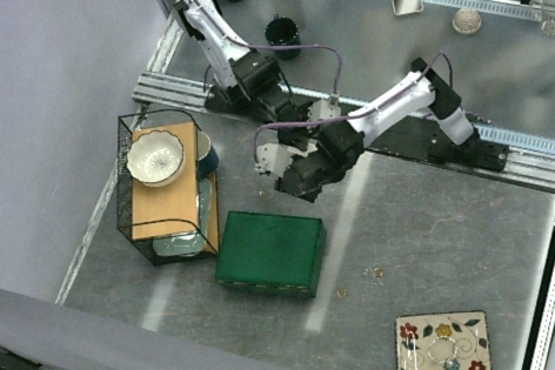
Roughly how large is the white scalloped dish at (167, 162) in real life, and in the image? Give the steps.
Physical size ≈ 13.4 cm
Edges: (126, 157), (184, 157)
Size in the image = 184 - 126 = 58 px
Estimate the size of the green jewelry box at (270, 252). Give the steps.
Physical size ≈ 24.3 cm
Edges: (220, 248), (322, 258)
Size in the image = √((322 - 220)² + (258 - 248)²) = 102 px
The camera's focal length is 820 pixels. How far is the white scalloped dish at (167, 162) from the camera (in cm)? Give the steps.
Depth = focal length × physical size / size in the image = 820 × 13.4 / 58 = 189.4 cm
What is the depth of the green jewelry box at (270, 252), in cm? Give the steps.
Depth = focal length × physical size / size in the image = 820 × 24.3 / 102 = 195.4 cm
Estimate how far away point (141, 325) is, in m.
1.99
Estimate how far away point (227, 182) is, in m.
2.11
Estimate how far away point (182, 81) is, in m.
2.24
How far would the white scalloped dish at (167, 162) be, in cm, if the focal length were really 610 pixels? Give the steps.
Depth = focal length × physical size / size in the image = 610 × 13.4 / 58 = 140.9 cm
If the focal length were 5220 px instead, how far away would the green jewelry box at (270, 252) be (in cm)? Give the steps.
Depth = focal length × physical size / size in the image = 5220 × 24.3 / 102 = 1243.6 cm
